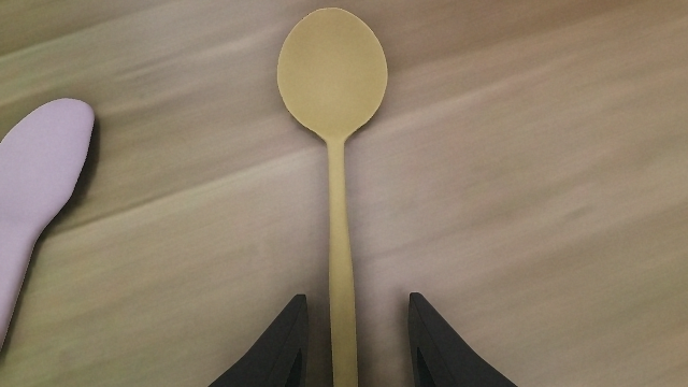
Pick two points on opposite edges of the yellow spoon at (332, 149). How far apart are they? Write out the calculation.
Actual span: about 12.4 cm
Edge pixels: (332, 7), (332, 363)
Span in the image = 363 - 7 = 356 px
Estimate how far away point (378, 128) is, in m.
0.136
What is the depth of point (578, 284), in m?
0.126
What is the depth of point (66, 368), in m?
0.122
